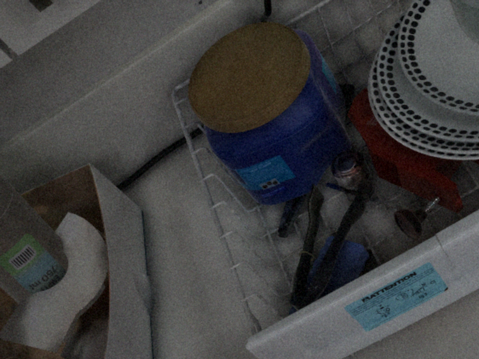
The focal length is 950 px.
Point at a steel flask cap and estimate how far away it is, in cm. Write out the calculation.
Location: (354, 168)
Edge pixels: (336, 179), (364, 160)
Span in the image = sqrt((364 - 336)^2 + (179 - 160)^2) = 34 px
Real span: about 4.0 cm
Depth = focal length * real span / span in the image = 950 * 4.0 / 34 = 111.8 cm
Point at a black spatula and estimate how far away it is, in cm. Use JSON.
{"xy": [292, 208], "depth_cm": 115.6}
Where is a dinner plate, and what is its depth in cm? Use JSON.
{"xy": [464, 157], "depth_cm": 100.2}
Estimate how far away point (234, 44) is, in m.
1.125
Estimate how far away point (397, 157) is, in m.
1.057
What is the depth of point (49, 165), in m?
1.242
